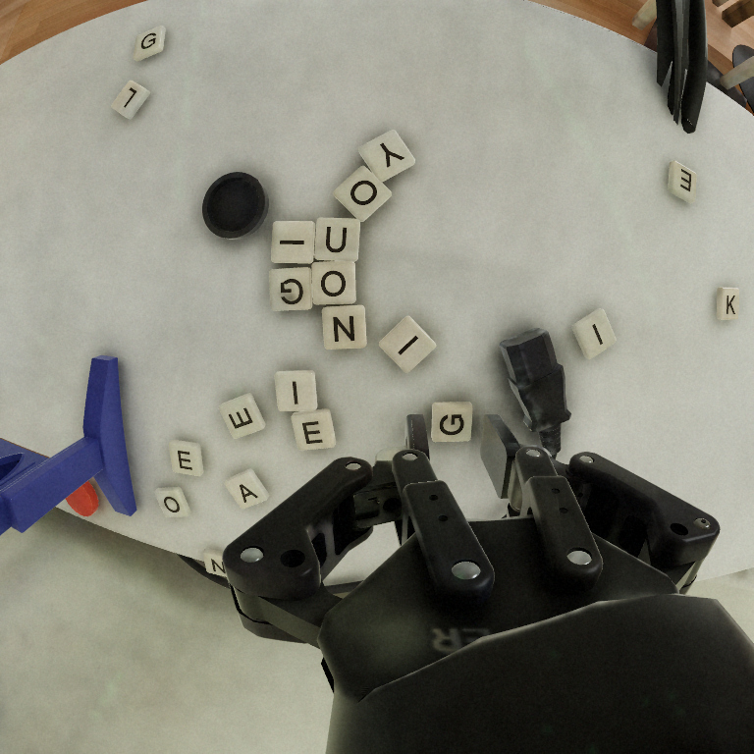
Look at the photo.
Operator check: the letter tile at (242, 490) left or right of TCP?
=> left
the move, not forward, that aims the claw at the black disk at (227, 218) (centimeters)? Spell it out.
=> left: ten centimetres; up: ten centimetres
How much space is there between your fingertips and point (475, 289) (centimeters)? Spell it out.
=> seven centimetres
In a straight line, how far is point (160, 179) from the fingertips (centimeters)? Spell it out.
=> nineteen centimetres
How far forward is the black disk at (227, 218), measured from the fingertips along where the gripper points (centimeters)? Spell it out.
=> one centimetre
